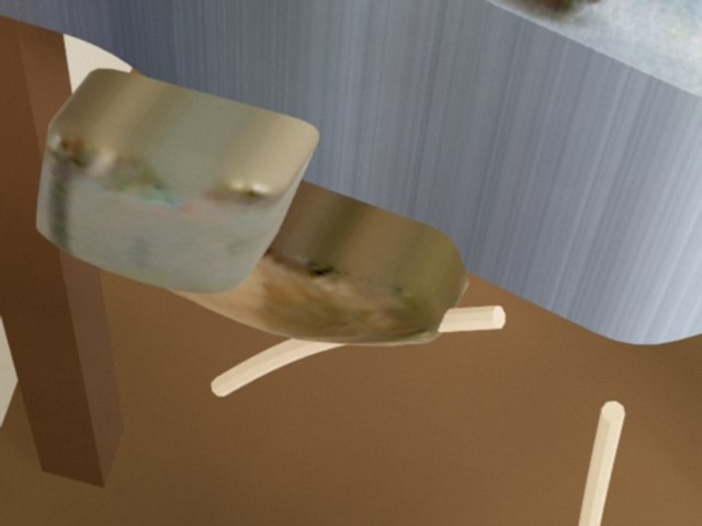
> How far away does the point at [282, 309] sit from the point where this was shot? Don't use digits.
Forty-four centimetres.
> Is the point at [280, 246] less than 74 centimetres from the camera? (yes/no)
Yes.
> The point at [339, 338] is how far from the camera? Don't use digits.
Forty-four centimetres.
